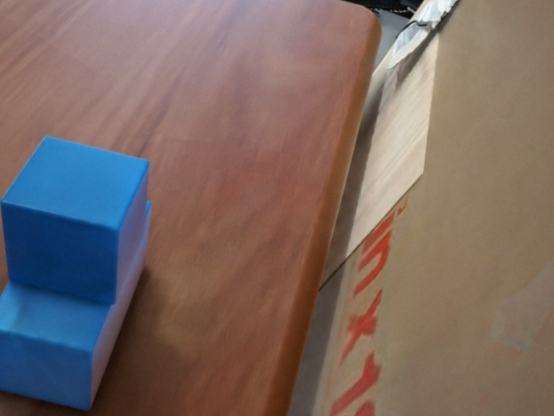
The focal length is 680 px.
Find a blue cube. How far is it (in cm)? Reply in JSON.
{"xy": [88, 196], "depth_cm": 17.0}
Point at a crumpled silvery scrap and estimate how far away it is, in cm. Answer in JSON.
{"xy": [432, 18], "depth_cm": 35.9}
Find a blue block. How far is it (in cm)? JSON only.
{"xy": [39, 322], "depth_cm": 17.5}
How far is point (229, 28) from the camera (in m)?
0.370
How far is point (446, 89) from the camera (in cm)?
28.6
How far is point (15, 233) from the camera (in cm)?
17.0
